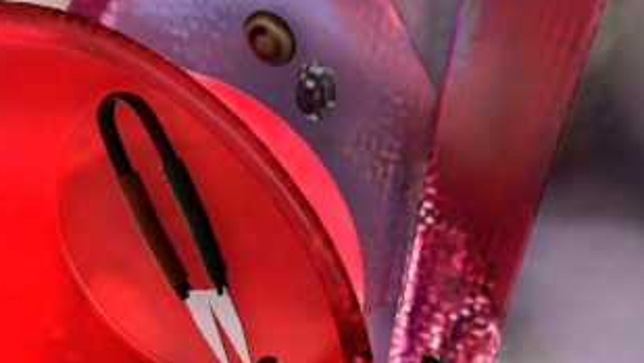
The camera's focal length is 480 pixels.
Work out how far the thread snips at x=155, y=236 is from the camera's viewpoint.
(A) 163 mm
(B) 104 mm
(A) 163 mm
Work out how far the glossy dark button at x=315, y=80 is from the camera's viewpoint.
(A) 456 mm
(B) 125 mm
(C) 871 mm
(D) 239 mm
(B) 125 mm
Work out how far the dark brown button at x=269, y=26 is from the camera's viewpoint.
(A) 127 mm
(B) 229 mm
(A) 127 mm
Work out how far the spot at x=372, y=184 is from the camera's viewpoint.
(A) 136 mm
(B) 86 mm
(A) 136 mm
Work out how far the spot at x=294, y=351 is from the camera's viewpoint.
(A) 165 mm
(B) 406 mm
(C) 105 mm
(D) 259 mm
(A) 165 mm
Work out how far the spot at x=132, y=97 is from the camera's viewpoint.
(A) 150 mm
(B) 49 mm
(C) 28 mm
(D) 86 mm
(A) 150 mm
